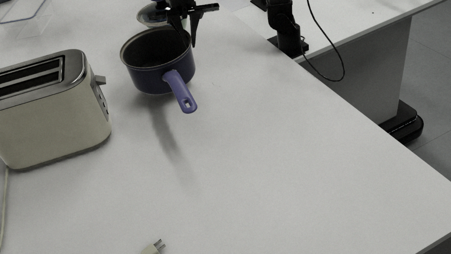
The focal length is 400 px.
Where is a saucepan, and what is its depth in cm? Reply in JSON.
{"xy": [167, 53], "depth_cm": 105.0}
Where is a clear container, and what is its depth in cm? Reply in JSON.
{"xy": [33, 29], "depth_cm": 135.7}
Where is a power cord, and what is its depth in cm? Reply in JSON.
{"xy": [1, 234], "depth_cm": 75.1}
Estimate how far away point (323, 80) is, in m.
1.36
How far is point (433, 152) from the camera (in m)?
1.68
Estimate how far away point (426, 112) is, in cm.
185.7
